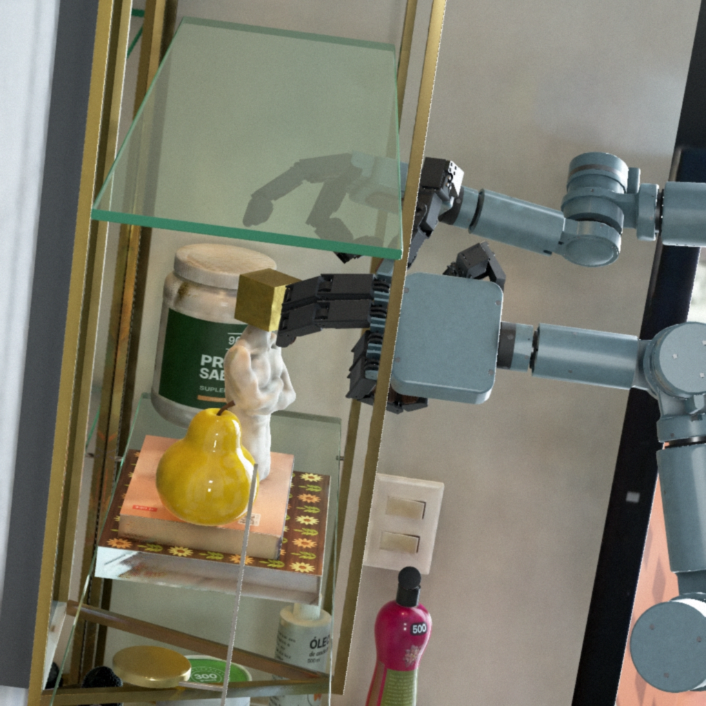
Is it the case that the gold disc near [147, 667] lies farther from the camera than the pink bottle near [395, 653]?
No.

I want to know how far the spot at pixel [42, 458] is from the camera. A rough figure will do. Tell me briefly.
Estimated at 2.1 m.

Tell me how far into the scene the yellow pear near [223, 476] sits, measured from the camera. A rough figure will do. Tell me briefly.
Close to 2.2 m.

